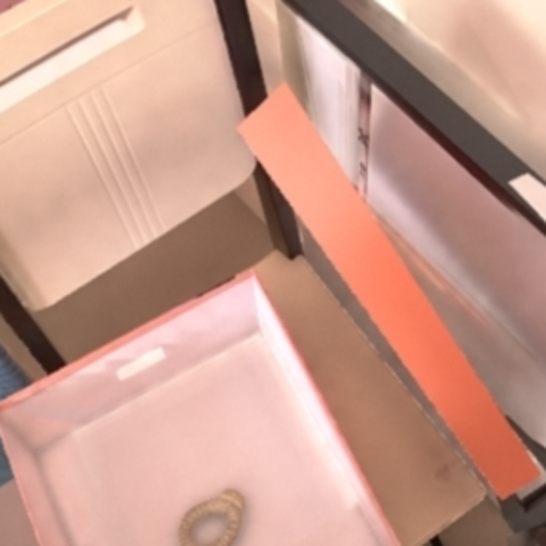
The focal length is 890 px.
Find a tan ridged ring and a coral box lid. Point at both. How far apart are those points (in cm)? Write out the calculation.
Tan ridged ring: pixel (233, 497), depth: about 94.6 cm
Coral box lid: pixel (326, 193), depth: about 63.9 cm
Offset in the image plane: about 33.2 cm
Depth offset = 94.6 - 63.9 = 30.7 cm
Straight-line distance = sqrt(offset in the image plane^2 + depth offset^2) = sqrt(33.2^2 + 30.7^2) = 45.2 cm
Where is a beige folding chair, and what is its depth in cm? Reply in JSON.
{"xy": [77, 153], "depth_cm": 83.6}
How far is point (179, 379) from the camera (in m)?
1.04
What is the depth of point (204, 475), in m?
0.98
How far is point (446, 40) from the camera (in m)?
0.83
